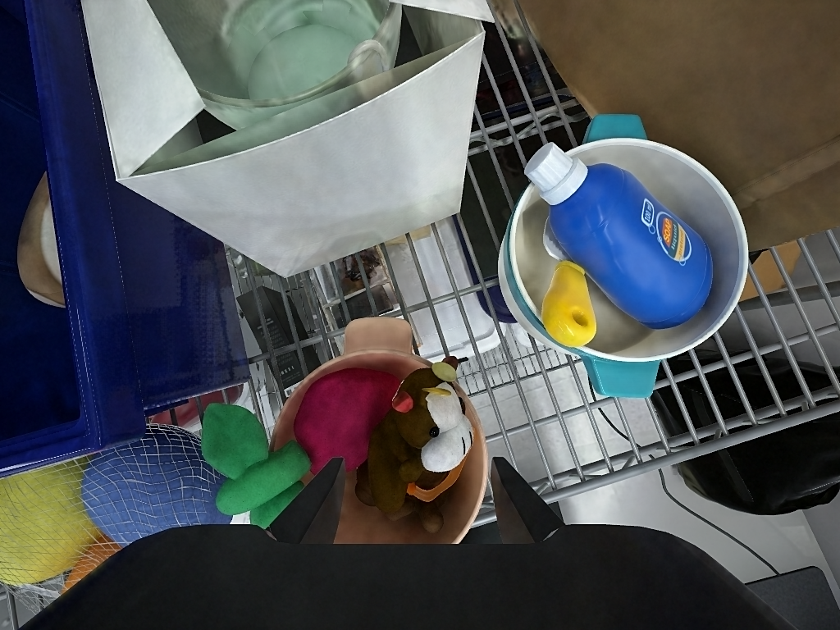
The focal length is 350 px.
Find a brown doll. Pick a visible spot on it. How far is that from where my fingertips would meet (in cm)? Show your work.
Where the fingertips would meet: at (418, 468), depth ≈ 12.8 cm
Brown doll: at (426, 424), depth ≈ 16.2 cm
Ahead = object depth - fingertip depth = 16.2 - 12.8 = 3.4 cm
Right of the fingertips ≈ 0.4 cm
Down from the fingertips ≈ -0.5 cm
Total distance = sqrt(ahead^2 + right^2 + down^2) = sqrt(3.4^2 + 0.4^2 + (-0.5)^2) = 3.5 cm
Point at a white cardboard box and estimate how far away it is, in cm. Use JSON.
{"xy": [211, 171], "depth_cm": 12.5}
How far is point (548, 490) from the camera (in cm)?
92.0
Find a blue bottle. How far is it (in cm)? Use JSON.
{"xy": [608, 215], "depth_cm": 17.3}
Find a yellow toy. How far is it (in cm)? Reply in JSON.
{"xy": [563, 317], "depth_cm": 16.7}
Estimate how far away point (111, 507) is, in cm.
18.0
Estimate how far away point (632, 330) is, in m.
0.238
